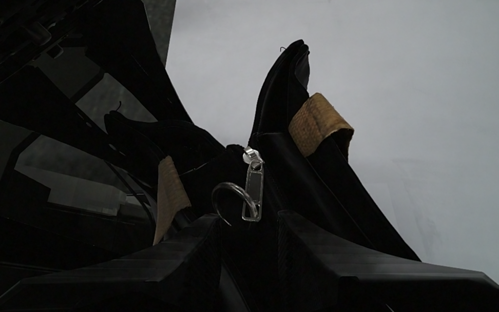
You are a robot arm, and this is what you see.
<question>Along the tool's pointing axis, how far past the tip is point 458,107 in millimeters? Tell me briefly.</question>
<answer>Something like 270 millimeters.</answer>
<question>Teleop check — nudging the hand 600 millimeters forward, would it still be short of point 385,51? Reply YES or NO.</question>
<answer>NO.</answer>
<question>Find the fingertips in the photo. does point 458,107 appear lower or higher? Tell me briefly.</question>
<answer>Point 458,107 is higher in the photo.</answer>
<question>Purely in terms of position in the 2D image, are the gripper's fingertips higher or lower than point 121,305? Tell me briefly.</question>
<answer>The gripper's fingertips are higher in the 2D image.</answer>
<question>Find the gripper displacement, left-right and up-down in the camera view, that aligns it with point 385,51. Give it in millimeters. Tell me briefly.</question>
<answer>195 millimeters to the right and 125 millimeters up.</answer>
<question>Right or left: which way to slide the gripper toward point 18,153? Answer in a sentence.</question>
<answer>The answer is left.</answer>
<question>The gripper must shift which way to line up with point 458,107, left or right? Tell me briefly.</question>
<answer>Right, no doubt.</answer>
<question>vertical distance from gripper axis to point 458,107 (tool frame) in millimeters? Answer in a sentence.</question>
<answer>That's 46 millimeters up, gripper frame.</answer>
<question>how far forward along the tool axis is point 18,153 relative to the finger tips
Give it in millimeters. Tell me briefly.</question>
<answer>234 millimeters along the approach axis.</answer>
